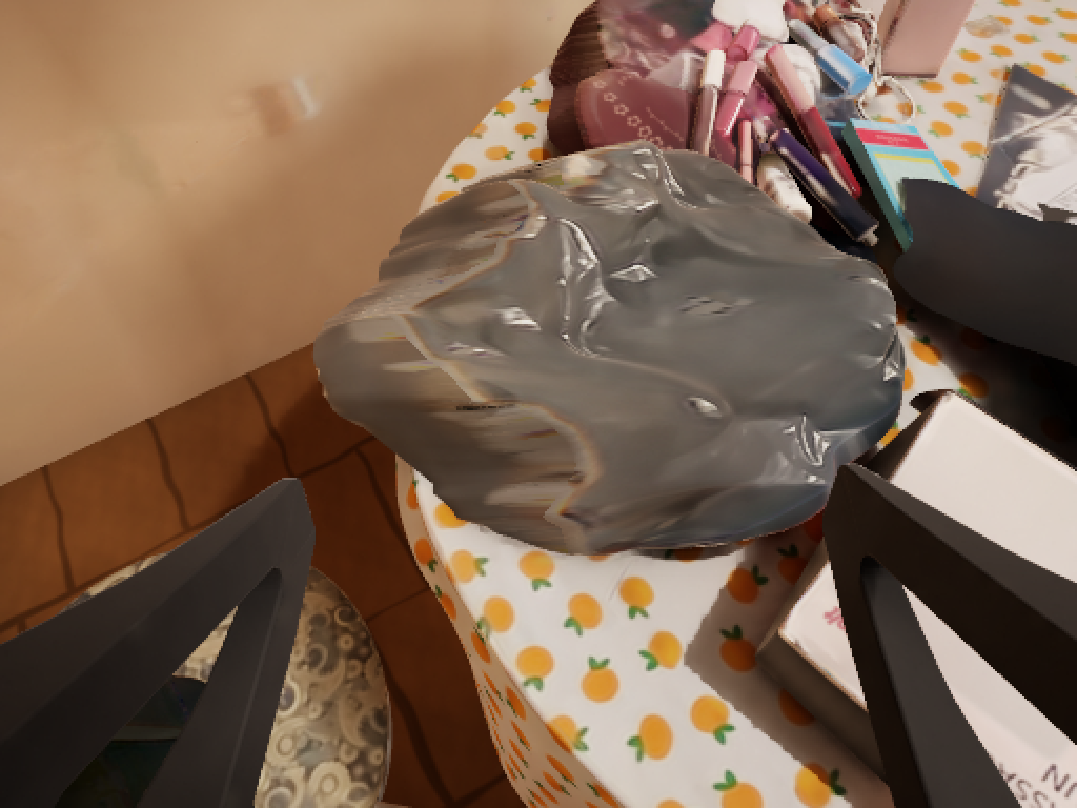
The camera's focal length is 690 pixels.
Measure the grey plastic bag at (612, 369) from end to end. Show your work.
Actual size ≈ 27.0 cm
Opposite edges: (482, 526), (761, 191)
Size in pixels = √((761 − 482)² + (526 − 191)²) = 436 px
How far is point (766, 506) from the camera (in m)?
0.332
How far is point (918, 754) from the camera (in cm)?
9.0
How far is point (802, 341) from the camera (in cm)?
34.2
